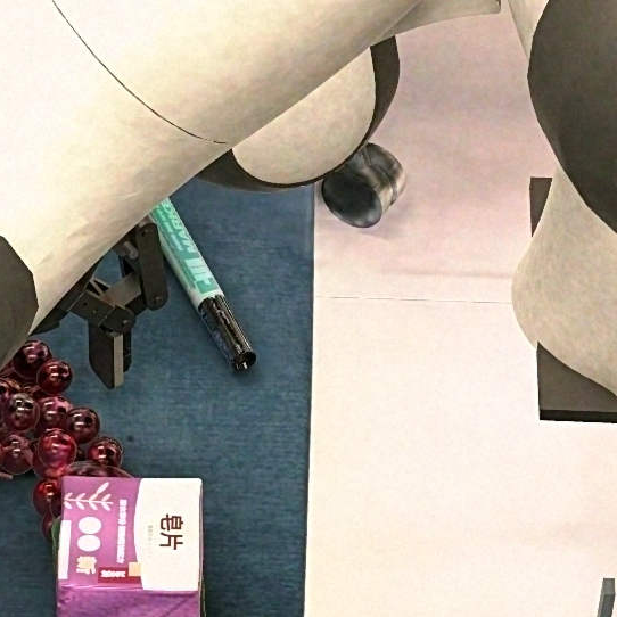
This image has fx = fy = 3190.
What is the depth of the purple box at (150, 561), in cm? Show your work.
Actual size ≈ 6.5 cm
Opposite edges: (56, 560), (202, 563)
Apparent size = sqrt((202 - 56)^2 + (563 - 560)^2) = 146 px
Distance = focal length * actual size / apparent size = 3190 * 6.5 / 146 = 142.0 cm
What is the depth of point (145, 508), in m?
1.449
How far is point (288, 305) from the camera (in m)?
1.639
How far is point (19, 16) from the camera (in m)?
0.791
